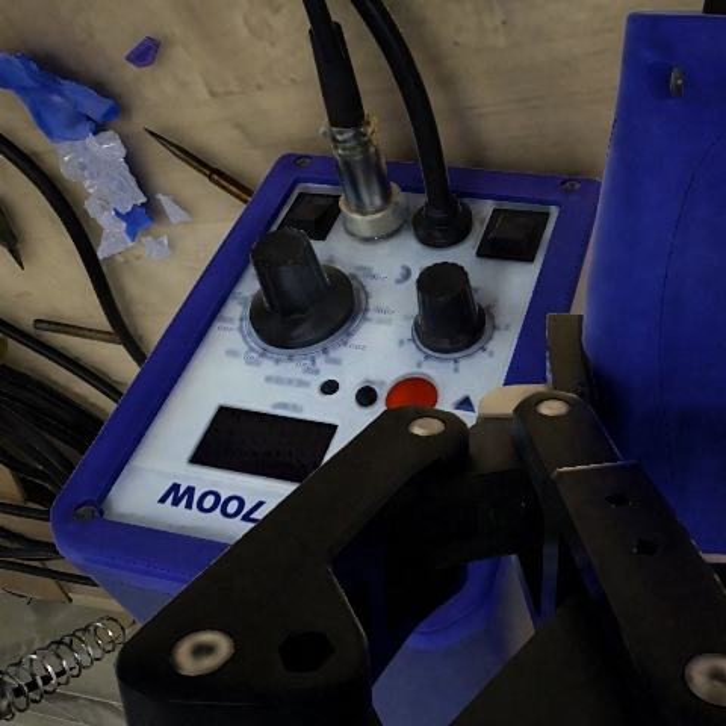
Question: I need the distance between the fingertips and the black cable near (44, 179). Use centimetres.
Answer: 24.4cm

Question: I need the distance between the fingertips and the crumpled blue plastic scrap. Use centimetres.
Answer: 21.2cm

